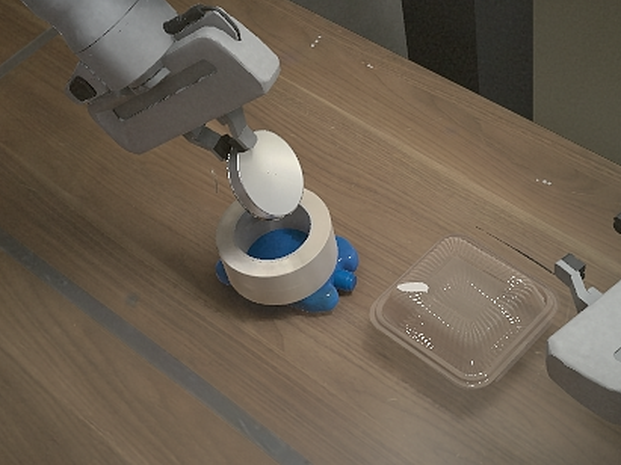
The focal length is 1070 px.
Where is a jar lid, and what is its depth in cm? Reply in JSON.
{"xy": [262, 169], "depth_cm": 98.8}
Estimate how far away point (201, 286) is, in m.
1.123
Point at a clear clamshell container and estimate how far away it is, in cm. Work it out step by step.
Position in the image: (446, 311)
Edge pixels: (406, 269), (526, 351)
Apparent span = √((526 − 406)² + (351 − 269)²) = 145 px
Physical span ≈ 13.2 cm
Distance = focal length × physical span / apparent span = 1070 × 13.2 / 145 = 97.4 cm
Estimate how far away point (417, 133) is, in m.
1.209
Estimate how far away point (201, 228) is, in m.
1.172
